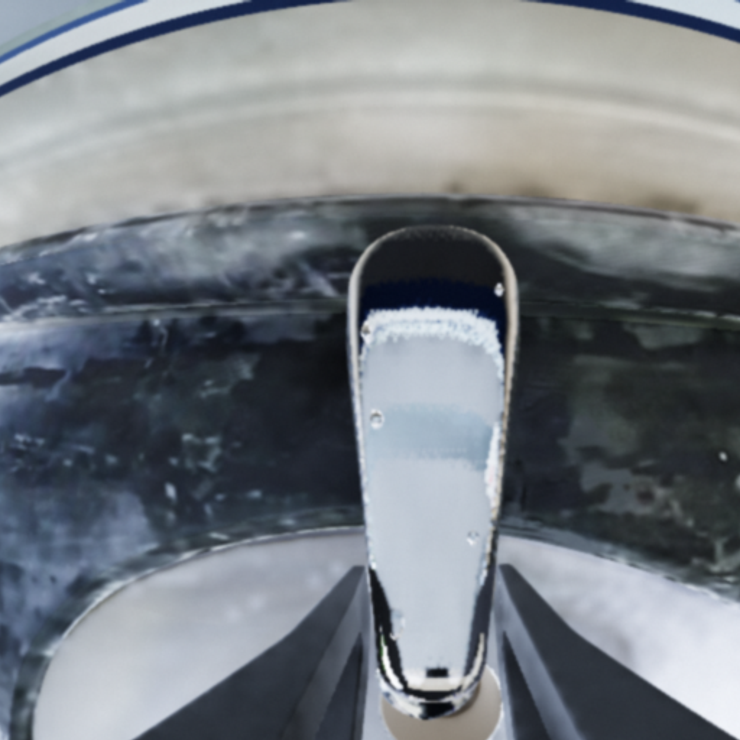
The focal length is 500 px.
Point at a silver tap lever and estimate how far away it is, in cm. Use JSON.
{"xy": [405, 308], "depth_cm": 12.7}
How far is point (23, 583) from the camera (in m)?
0.21
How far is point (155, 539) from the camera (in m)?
0.22
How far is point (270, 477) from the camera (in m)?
0.23
